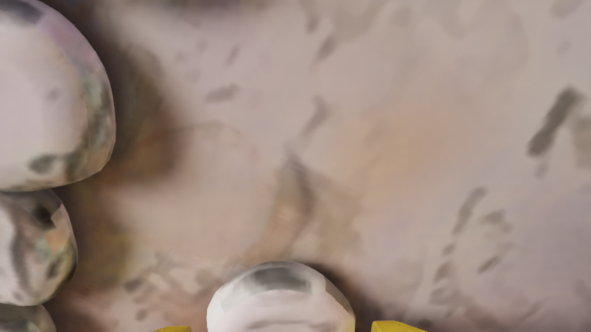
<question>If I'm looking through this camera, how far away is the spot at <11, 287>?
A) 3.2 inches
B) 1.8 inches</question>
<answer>A)</answer>
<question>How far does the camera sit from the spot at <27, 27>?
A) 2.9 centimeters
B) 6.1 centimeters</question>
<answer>B)</answer>
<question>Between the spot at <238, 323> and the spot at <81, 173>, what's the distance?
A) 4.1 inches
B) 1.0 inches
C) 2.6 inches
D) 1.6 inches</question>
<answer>D)</answer>
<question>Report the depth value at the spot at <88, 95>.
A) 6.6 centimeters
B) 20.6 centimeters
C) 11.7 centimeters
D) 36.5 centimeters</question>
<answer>A)</answer>
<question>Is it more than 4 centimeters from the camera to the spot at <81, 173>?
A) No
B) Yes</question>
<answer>B)</answer>
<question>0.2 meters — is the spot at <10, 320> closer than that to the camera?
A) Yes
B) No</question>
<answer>A)</answer>
